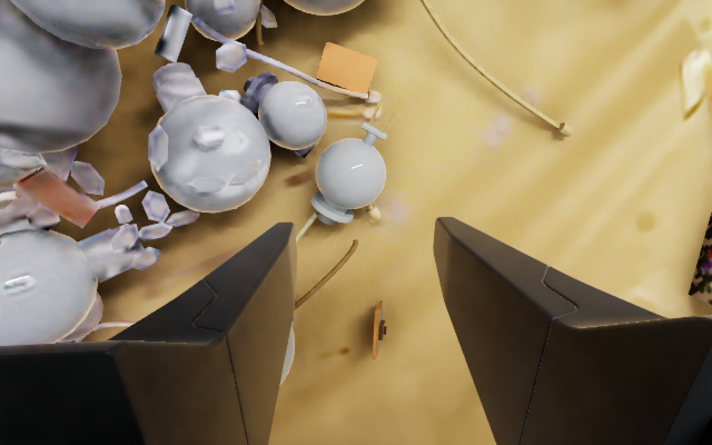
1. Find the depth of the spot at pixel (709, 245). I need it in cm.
17.2 cm
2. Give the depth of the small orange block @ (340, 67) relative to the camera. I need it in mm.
152 mm
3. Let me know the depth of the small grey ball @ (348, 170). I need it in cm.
13.8 cm
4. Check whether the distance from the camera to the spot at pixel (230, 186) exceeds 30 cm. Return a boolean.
false
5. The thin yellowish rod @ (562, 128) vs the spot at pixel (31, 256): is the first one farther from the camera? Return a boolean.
true
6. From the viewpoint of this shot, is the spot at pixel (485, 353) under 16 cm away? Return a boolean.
true
